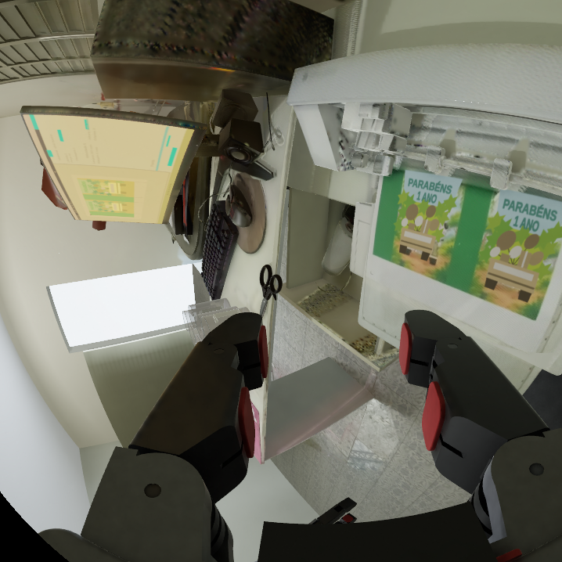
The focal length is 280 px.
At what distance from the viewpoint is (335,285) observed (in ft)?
2.76

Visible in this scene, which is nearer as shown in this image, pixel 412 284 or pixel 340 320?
pixel 412 284

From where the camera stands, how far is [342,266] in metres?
0.73

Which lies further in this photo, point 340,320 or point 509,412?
point 340,320

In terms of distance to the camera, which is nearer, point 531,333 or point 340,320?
point 531,333

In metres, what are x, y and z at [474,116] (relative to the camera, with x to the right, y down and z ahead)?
(0.208, -0.176, 0.213)

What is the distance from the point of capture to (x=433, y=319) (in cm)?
17.9

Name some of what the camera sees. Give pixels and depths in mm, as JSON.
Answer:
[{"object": "monitor", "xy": [94, 157], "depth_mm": 416}, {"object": "white cutting plotter", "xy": [474, 78], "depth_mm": 152}, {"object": "dark speckled box", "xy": [221, 27], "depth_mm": 315}, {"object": "black keyboard", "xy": [214, 269], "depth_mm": 866}]

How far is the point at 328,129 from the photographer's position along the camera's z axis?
0.38 m

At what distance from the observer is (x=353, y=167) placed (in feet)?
1.45

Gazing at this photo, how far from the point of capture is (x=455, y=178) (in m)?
0.29

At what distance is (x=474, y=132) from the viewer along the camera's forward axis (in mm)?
243

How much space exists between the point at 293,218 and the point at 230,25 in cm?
49.9

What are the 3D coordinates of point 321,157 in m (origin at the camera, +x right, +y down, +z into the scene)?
(0.066, -0.210, 0.441)

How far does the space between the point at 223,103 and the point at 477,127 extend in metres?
0.51

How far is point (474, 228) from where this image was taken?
283 millimetres

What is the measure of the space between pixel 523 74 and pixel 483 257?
22.4 centimetres

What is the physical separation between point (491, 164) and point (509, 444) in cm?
31.0
